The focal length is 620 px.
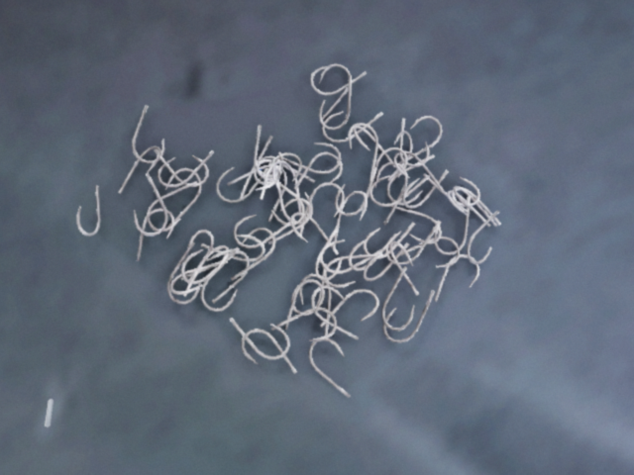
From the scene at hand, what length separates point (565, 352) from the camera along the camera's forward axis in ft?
0.492

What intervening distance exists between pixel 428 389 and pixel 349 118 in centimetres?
6.8

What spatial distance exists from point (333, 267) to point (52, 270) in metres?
0.065

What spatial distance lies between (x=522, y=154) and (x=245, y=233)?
0.238 feet

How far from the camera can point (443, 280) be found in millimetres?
147

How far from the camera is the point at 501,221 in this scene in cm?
15.5

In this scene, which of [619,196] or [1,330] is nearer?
[1,330]

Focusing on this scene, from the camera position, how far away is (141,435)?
0.136 m

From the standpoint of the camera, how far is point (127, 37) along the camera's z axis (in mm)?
154

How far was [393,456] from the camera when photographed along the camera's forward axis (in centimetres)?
14.1

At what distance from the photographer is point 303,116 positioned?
0.155m

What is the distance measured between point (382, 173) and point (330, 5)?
47 mm

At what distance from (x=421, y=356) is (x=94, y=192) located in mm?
86

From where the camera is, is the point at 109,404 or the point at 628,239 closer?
the point at 109,404

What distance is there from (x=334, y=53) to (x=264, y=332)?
7.3 cm

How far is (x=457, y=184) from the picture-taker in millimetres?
156

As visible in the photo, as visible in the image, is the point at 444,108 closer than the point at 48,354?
No

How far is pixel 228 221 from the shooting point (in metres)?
0.148

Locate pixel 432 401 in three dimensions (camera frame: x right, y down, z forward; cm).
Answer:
(2.6, 3.8, 14.4)

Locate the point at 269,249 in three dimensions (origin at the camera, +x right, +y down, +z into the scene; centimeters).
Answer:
(-1.1, 0.3, 14.7)

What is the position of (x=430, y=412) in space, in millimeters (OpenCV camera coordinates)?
(26, 40, 144)
